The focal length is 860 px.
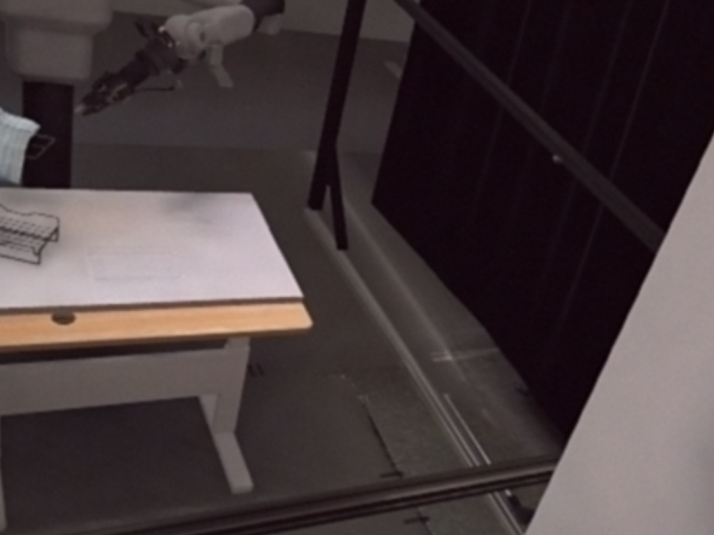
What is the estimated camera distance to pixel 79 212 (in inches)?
88.12

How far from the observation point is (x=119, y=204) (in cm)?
231.3

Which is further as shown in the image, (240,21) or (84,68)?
(84,68)

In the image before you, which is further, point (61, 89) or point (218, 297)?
point (61, 89)

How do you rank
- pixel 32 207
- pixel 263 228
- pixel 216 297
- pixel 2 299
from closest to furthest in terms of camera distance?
pixel 2 299 < pixel 216 297 < pixel 32 207 < pixel 263 228

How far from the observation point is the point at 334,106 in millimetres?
3460

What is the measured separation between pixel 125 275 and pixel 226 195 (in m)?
0.500

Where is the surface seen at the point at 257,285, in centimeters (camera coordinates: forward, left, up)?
(213.9, 24.2, -4.6)

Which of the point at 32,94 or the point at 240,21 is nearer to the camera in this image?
the point at 240,21

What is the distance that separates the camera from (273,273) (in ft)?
7.211

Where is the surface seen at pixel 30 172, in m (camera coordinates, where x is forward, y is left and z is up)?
(2.552, 0.919, 0.263)

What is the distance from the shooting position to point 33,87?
7.922 ft

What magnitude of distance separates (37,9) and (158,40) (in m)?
0.408

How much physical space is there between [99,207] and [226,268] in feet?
1.248

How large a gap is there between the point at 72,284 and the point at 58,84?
0.696 meters

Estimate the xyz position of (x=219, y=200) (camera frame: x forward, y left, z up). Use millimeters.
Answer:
(2442, 378, 182)

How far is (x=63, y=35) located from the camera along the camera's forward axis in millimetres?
2334

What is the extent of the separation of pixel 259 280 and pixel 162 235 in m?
0.283

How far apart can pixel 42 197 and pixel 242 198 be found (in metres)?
0.514

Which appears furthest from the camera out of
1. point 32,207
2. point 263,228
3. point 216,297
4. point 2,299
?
point 263,228

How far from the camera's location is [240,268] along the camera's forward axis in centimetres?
218.6

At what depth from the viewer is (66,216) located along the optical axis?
7.261ft

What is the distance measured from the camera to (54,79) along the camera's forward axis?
7.854ft
